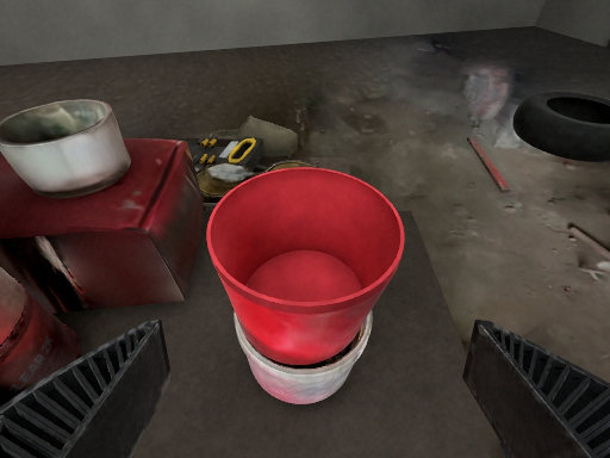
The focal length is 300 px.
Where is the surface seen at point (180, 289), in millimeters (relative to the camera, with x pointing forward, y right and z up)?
(297, -124, -60)

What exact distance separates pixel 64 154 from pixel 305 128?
1.893m

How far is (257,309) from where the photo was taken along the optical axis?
0.464 ft

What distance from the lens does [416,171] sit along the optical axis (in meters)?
1.629

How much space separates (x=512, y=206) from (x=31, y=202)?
168.4cm

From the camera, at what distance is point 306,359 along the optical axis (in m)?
0.186

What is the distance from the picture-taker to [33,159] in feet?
0.696

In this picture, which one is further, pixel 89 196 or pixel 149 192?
pixel 149 192

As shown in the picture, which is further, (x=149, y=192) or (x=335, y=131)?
(x=335, y=131)

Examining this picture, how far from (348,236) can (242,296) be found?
115 millimetres

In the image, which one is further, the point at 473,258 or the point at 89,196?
the point at 473,258

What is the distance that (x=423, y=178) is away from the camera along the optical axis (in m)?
1.582

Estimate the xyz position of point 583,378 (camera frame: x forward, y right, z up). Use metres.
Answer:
(0.080, 0.075, -0.040)

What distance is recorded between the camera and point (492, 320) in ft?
3.304

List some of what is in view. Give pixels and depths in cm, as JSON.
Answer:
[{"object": "red bar", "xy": [489, 165], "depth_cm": 162.6}, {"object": "off-white round container", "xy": [58, 141], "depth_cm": 21.1}]

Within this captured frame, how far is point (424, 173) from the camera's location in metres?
1.612

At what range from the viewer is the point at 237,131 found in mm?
933

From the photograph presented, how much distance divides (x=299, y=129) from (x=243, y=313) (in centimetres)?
195.9
